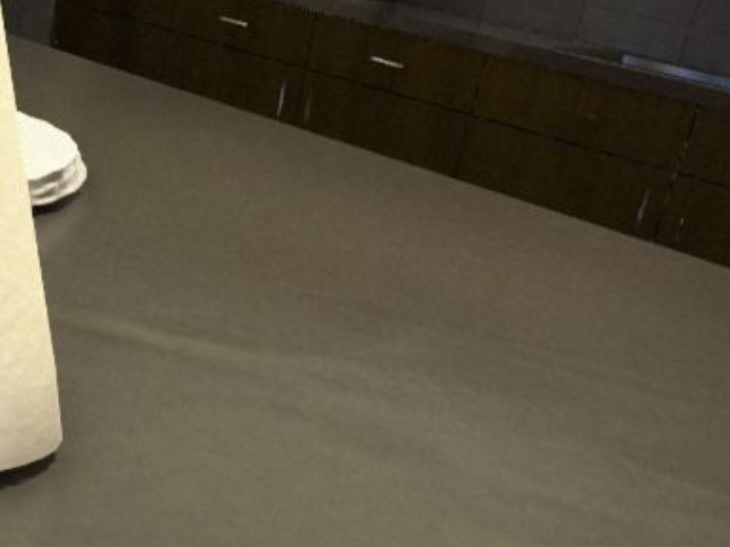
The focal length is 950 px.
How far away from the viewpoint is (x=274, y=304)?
1.385 feet

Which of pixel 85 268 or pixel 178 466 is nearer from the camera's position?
pixel 178 466

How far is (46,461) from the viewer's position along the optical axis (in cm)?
27.0

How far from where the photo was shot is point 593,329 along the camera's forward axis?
1.587 ft

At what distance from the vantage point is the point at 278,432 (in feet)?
1.04

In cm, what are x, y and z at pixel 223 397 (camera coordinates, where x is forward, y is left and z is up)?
(33.1, 5.0, -4.4)

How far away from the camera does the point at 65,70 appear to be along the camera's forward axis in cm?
83.6

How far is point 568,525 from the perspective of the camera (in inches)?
11.97

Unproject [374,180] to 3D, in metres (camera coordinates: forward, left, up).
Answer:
(0.685, -0.006, 0.067)

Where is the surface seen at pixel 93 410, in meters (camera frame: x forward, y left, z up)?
(0.302, 0.088, -0.045)

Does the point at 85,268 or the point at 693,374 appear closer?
the point at 85,268

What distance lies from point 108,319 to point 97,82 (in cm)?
50.3

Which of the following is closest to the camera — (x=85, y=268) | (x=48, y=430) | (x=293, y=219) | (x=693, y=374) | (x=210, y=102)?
(x=48, y=430)

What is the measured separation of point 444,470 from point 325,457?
0.133 feet

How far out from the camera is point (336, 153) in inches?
29.21

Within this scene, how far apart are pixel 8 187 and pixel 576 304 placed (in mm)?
354

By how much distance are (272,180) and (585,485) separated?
1.153ft

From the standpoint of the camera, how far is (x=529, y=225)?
0.65m

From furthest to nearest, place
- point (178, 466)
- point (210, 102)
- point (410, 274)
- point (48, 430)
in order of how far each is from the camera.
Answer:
point (210, 102) > point (410, 274) > point (178, 466) > point (48, 430)

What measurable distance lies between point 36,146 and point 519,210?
1.111 ft

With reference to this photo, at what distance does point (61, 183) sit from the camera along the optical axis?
47.9 centimetres

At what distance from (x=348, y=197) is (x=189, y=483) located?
0.37m

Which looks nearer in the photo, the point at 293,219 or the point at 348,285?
the point at 348,285
